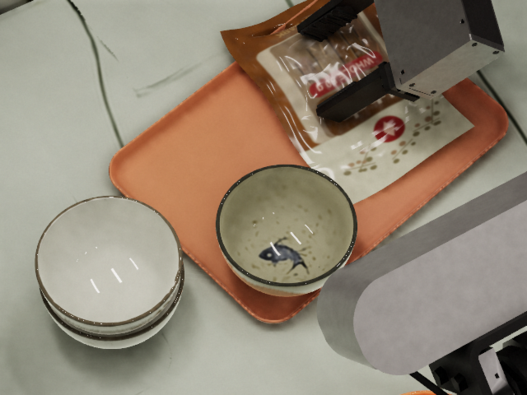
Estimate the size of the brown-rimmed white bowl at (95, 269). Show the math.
Real size: about 11.7 cm
Edge pixels: (58, 313), (159, 212)
Size in the image = sqrt((159 - 58)^2 + (313 - 212)^2) = 143 px
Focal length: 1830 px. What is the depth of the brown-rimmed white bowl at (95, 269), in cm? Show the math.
Distance from the camera = focal length * real size / size in the image = 1830 * 11.7 / 143 = 149.7 cm
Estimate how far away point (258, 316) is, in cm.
148.2
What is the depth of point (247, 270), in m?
1.498
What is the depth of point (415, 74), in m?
1.473
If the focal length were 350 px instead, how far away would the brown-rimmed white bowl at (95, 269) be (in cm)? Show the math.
Distance from the camera = focal length * real size / size in the image = 350 * 11.7 / 143 = 28.6 cm
